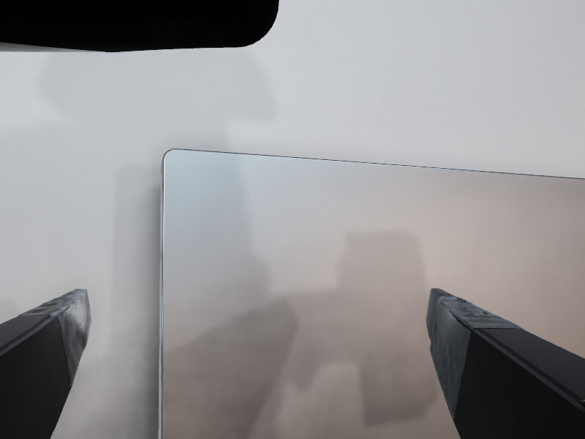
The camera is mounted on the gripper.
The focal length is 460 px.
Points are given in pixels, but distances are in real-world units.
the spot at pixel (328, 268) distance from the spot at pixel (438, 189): 5.7 cm
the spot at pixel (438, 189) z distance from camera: 18.0 cm
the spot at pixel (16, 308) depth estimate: 14.2 cm
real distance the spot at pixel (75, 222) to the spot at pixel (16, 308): 3.3 cm
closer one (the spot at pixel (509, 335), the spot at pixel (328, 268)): The spot at pixel (509, 335)
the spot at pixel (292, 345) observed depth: 14.9 cm
